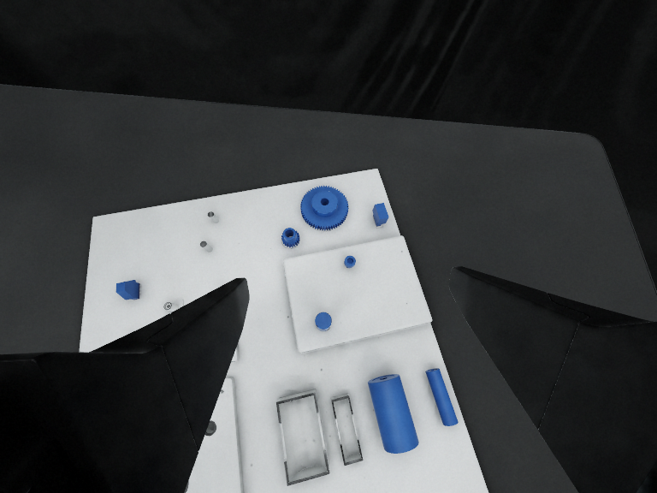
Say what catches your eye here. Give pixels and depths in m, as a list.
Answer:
- thin blue cylinder (436,375): 0.268 m
- thick blue cylinder (394,403): 0.242 m
- large blue gear (317,213): 0.329 m

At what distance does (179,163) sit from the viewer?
376 mm

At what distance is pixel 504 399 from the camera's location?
0.919 ft

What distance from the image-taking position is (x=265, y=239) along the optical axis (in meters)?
0.332

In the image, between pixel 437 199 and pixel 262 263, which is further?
pixel 437 199

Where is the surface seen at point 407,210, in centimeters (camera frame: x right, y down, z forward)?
(10.9, -4.9, 35.8)

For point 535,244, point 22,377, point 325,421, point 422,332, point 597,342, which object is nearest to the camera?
point 22,377

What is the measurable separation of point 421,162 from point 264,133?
0.791 feet

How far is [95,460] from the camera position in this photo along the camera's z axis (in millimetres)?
44

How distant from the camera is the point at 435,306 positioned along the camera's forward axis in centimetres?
31.3

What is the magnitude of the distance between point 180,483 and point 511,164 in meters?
0.485

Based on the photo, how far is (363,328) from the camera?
11.15 inches

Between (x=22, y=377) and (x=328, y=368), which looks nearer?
(x=22, y=377)

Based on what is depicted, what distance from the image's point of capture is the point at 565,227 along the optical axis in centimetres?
35.5

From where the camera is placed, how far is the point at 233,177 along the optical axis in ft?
1.214

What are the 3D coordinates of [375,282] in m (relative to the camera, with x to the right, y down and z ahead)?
(0.055, 0.041, 0.302)

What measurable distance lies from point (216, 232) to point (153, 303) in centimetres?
10.7

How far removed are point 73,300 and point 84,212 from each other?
118 millimetres
